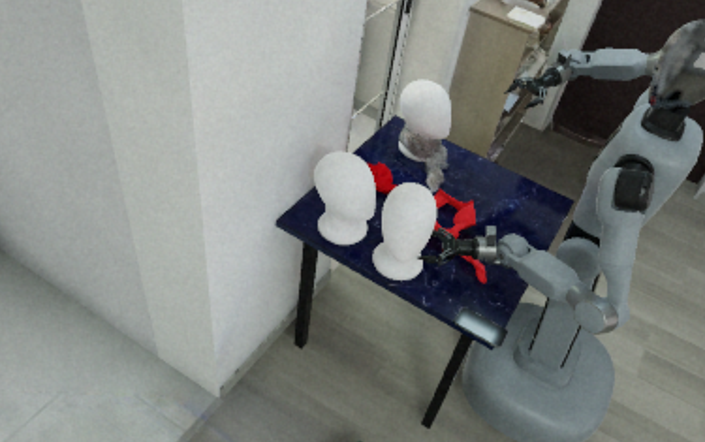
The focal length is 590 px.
Let me know the depth of the phone seen at (478,326). 1.74 m
Say the depth of the grey scarf seen at (423,149). 2.22 m
How far off is point (591,239) from whoever took this picture? 1.80 m
